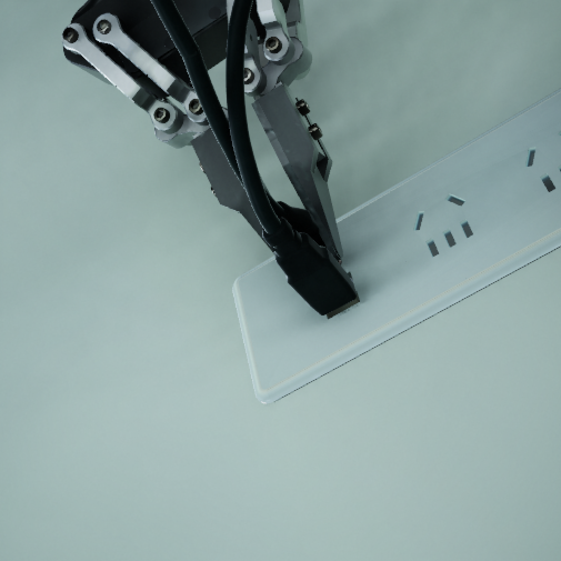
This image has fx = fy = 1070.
how far away is the black usb cable at x=238, y=134 from the camera in this shot
Roughly is fine. Tell me briefly. Answer: It's roughly 31 centimetres from the lens.
What's the straight distance from the surface at x=499, y=502 over to the black usb cable at x=238, y=134? Roughly is fine. Tell me briefly. Answer: It's about 13 centimetres.
What distance separates the surface at x=530, y=208 from the camera? Roughly is fine. Tell me briefly. Answer: Close to 34 centimetres.
